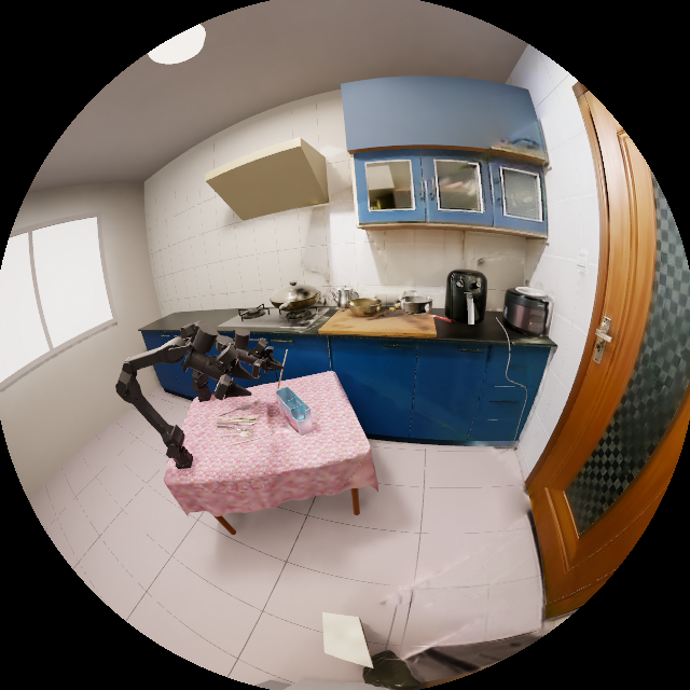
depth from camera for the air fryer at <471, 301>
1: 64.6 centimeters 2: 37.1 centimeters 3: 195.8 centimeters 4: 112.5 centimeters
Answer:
4
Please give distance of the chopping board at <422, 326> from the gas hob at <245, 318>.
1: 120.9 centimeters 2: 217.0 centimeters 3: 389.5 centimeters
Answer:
1
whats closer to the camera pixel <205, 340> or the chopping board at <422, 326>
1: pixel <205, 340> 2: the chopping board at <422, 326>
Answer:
1
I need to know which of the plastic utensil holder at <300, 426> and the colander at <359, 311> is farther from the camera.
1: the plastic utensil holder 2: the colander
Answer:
2
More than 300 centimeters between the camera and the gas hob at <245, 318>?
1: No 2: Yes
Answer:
1
